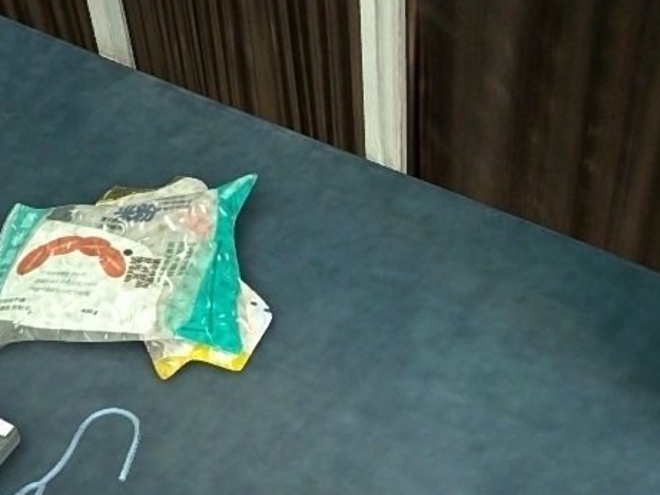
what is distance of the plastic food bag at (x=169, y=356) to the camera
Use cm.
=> 103.3 cm
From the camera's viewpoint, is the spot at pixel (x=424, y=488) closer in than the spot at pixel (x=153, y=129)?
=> Yes
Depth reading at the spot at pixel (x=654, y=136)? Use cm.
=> 134.3 cm
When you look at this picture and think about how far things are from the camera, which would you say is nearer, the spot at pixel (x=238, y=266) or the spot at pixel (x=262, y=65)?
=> The spot at pixel (x=238, y=266)
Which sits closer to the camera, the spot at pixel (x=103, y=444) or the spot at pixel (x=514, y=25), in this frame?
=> The spot at pixel (x=103, y=444)
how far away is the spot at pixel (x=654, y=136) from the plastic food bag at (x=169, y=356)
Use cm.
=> 60.4 cm
